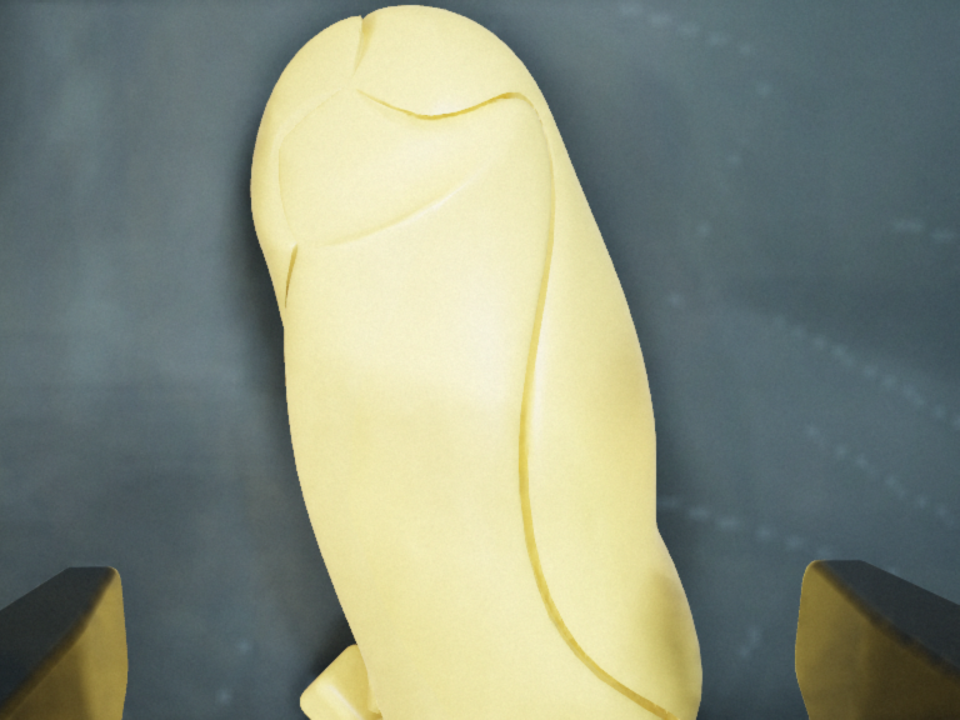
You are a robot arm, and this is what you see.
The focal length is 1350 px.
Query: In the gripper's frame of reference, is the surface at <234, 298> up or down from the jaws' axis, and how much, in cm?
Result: 1 centimetre up
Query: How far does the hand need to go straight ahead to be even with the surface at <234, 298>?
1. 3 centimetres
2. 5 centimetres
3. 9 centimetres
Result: 2
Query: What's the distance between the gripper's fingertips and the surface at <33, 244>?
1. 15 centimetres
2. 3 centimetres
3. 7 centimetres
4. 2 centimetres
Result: 3
